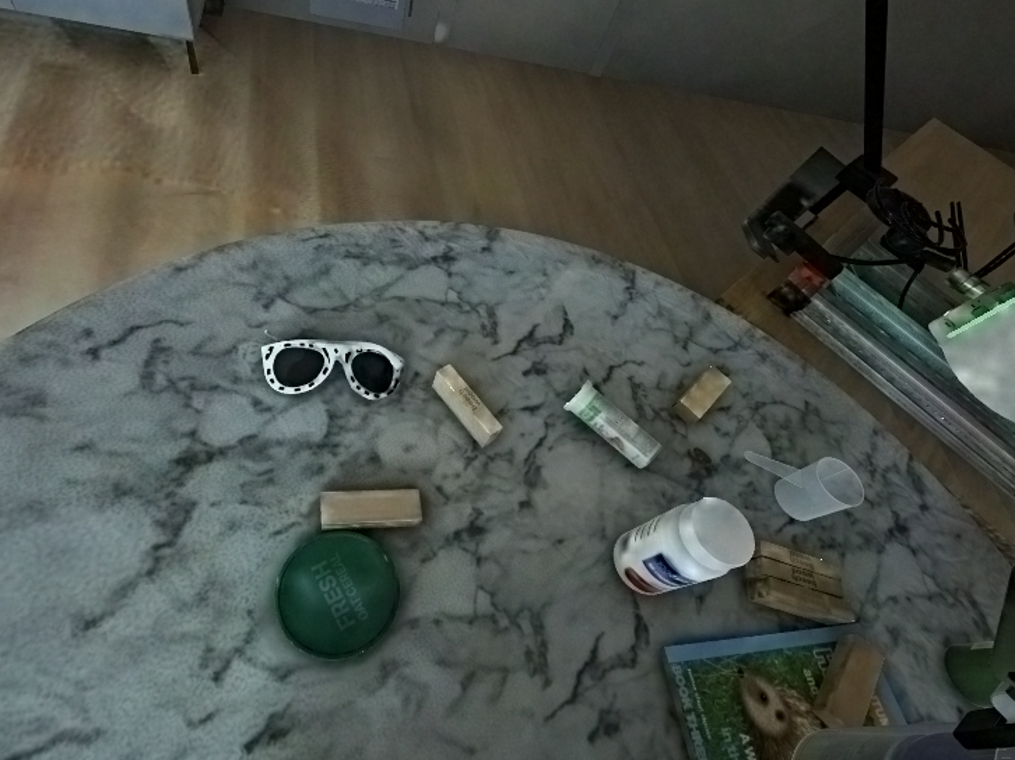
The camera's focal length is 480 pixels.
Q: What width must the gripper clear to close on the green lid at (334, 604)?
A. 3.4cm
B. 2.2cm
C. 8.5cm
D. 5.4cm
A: C
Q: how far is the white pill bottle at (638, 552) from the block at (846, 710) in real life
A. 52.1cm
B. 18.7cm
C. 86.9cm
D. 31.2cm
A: B
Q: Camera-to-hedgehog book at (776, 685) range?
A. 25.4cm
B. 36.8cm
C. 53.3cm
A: B
